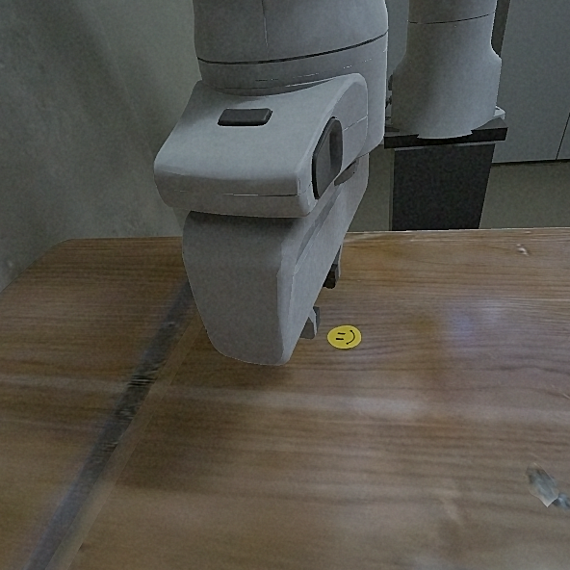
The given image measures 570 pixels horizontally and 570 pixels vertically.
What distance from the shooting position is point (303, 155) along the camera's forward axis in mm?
136

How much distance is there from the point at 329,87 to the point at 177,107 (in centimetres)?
77.8

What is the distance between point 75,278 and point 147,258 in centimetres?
8.0

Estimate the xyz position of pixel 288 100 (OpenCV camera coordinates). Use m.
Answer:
(0.001, -0.072, 0.155)

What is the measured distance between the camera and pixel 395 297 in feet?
1.128

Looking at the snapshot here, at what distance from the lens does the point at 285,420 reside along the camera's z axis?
267 millimetres

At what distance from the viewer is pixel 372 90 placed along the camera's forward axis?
0.566 feet

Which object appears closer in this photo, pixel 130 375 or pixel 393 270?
pixel 130 375

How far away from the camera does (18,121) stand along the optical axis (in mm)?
471

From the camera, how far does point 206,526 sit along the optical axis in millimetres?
222

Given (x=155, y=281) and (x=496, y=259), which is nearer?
(x=496, y=259)

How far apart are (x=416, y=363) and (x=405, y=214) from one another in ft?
1.391

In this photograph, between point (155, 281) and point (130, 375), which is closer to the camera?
point (130, 375)

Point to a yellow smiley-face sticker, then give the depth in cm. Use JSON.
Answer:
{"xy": [341, 341], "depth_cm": 31.2}

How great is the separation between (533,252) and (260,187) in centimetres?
32.9

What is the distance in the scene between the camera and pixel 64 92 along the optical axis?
54.1 cm

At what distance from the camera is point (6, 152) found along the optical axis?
0.455 metres

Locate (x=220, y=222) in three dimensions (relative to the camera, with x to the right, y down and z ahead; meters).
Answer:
(-0.026, -0.025, 0.161)
